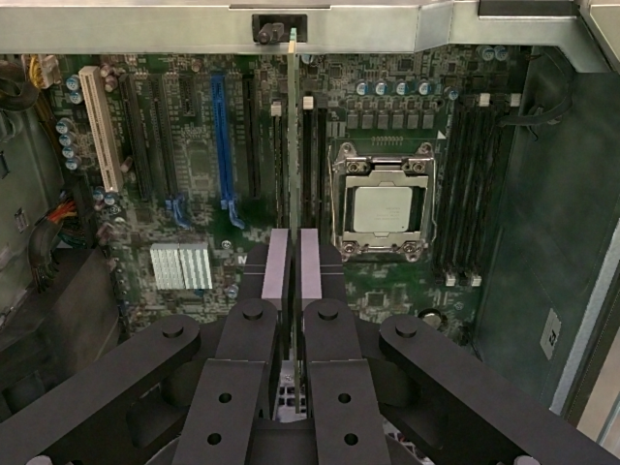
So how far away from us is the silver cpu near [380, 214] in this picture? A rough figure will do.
It's 15 inches away.
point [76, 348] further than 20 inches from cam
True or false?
False.
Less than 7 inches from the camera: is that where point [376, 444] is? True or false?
True.
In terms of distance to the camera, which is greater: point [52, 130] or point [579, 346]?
That would be point [52, 130].
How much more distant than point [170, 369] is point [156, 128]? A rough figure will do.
I'd say 9 inches.
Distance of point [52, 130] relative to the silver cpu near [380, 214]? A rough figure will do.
Estimated: 9 inches.
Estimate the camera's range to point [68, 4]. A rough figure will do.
It's 7 inches away.
